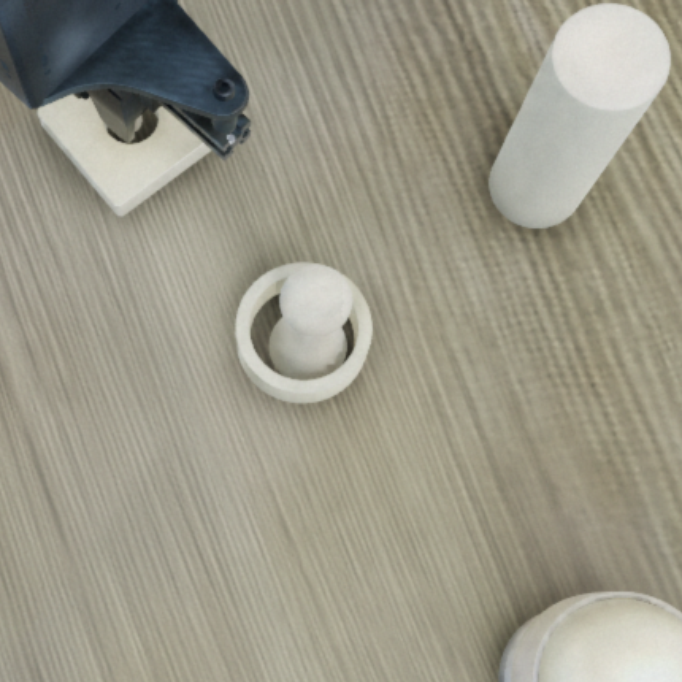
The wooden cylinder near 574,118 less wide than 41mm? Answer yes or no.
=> Yes.
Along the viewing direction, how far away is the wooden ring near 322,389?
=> Approx. 384mm.
